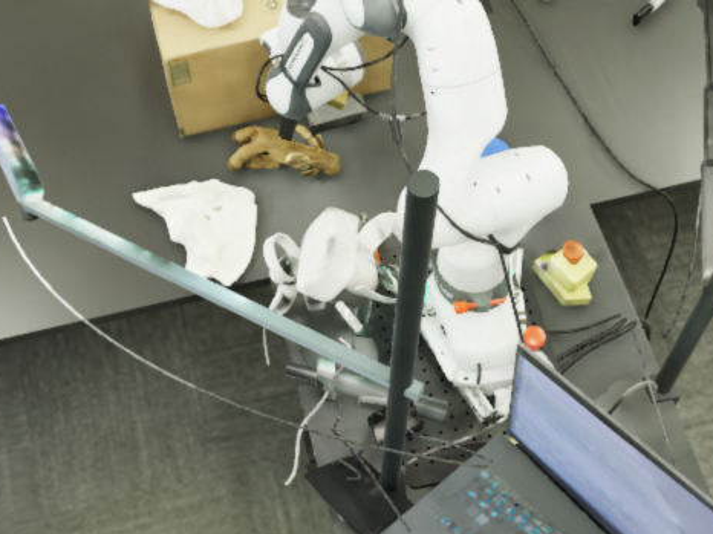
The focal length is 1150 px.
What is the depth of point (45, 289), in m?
2.27
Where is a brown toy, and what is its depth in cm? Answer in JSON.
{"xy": [319, 155], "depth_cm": 232.4}
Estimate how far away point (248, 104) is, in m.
2.38
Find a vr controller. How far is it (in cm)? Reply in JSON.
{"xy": [279, 271], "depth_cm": 190.6}
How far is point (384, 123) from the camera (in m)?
2.42
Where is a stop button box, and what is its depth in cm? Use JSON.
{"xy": [553, 260], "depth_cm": 200.2}
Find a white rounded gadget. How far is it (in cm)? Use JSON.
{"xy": [351, 279], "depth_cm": 183.2}
